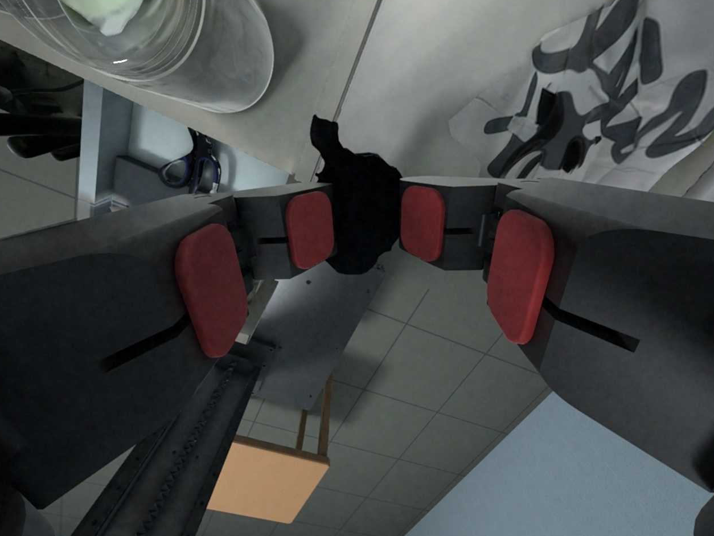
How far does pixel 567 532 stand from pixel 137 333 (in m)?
1.850

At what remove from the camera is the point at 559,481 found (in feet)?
4.057

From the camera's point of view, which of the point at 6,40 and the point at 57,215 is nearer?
the point at 6,40

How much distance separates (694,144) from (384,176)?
8.88 inches

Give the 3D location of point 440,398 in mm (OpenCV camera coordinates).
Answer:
(449, 699, 1405)

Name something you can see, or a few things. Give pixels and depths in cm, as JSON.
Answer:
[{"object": "stool", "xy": [279, 479], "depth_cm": 89.4}]

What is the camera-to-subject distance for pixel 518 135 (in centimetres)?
21.5

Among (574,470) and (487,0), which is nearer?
(487,0)

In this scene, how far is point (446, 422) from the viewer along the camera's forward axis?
1486 mm

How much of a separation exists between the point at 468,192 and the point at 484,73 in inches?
6.25

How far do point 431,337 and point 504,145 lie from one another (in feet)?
3.700

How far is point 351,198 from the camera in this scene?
0.136 meters

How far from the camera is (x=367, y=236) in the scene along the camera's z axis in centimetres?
14.7

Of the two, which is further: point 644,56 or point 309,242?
point 644,56

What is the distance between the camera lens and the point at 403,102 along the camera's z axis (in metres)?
0.205

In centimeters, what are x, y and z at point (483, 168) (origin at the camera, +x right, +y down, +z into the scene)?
(11.0, -8.7, 22.7)

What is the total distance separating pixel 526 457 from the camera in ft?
4.624

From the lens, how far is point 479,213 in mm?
110
